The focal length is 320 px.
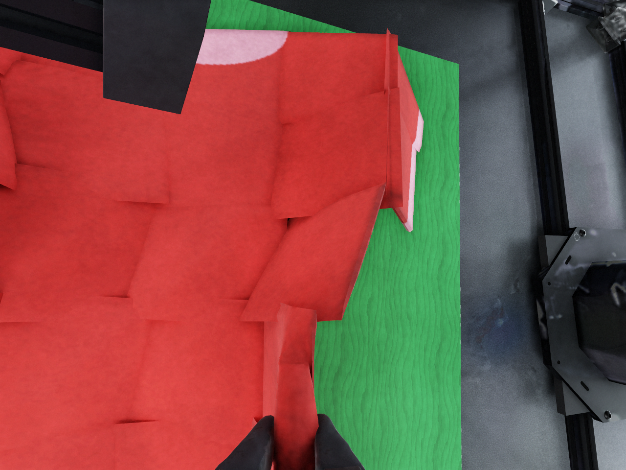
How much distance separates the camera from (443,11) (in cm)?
39.0

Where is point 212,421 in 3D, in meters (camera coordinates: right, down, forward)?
(-0.056, 0.104, 0.180)

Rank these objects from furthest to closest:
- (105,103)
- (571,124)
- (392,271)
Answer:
(571,124) → (392,271) → (105,103)

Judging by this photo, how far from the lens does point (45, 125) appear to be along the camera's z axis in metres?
0.179

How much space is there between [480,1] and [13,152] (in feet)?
1.680

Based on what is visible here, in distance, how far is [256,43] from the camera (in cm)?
23.1

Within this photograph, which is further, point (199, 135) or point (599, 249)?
point (599, 249)

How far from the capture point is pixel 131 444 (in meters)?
0.172

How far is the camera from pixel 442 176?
0.266 metres

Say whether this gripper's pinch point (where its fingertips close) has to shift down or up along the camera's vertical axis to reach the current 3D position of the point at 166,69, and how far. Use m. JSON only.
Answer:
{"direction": "up", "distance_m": 0.086}

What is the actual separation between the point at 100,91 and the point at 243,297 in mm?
151

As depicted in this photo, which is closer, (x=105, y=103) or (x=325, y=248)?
(x=325, y=248)

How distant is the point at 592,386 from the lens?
333 millimetres

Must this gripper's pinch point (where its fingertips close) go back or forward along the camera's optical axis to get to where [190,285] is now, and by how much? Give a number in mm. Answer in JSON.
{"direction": "forward", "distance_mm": 84}

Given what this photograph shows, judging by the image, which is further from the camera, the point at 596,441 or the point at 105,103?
the point at 596,441

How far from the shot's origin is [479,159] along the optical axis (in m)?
0.373

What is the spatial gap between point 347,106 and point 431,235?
11.9 centimetres

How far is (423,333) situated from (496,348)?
158 millimetres

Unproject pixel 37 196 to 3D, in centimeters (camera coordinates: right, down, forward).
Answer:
(-14.4, -2.0, 16.8)

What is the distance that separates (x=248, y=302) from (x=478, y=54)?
413mm

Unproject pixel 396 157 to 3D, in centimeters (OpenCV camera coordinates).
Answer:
(4.9, -4.5, 18.7)

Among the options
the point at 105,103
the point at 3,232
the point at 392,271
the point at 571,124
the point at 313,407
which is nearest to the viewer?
the point at 313,407

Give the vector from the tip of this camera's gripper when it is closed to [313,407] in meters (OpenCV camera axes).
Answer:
(0.006, -0.014, -0.009)

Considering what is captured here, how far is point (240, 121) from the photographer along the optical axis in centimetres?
21.9

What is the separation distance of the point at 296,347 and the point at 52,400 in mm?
145

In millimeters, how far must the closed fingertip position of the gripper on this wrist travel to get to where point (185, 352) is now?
103

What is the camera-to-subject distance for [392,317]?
236 mm
